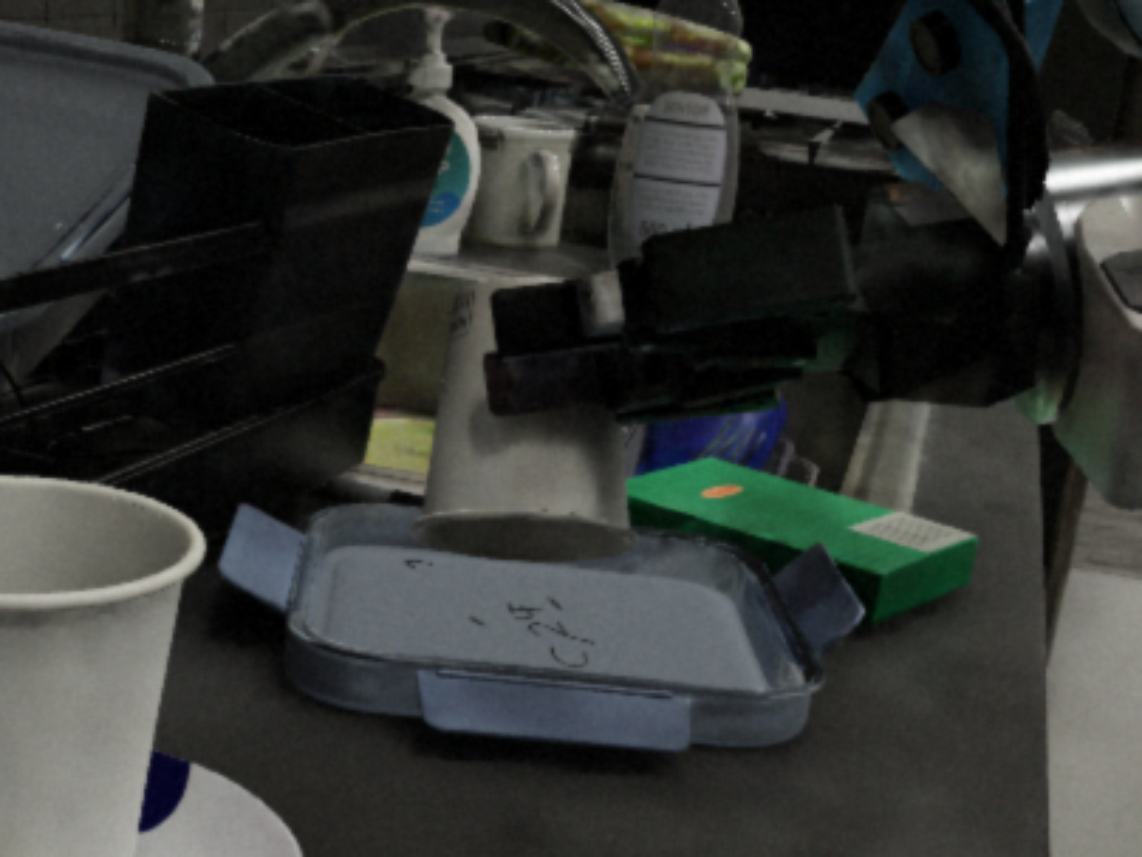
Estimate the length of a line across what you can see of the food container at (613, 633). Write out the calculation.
Real span ≈ 18.5 cm
Edge pixels: (254, 599), (825, 653)
Apparent span = √((825 − 254)² + (653 − 599)²) = 574 px
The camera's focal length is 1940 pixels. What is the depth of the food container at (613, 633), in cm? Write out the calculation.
Depth = focal length × real span / apparent span = 1940 × 18.5 / 574 = 62.5 cm
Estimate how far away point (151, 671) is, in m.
0.401
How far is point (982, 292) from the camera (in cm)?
59.8
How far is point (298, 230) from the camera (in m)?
0.669
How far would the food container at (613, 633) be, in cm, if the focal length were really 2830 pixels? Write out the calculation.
Depth = focal length × real span / apparent span = 2830 × 18.5 / 574 = 91.2 cm
